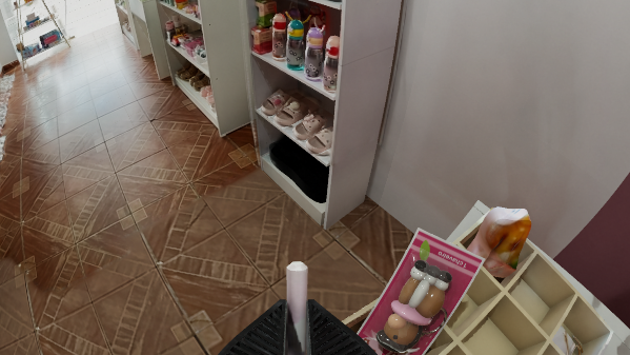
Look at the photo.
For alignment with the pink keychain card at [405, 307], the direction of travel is right.
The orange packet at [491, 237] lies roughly 204 mm from the fingertips.
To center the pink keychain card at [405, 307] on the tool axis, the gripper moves 79 mm right and 50 mm down.
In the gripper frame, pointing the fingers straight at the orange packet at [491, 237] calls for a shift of 175 mm right and 24 mm down.
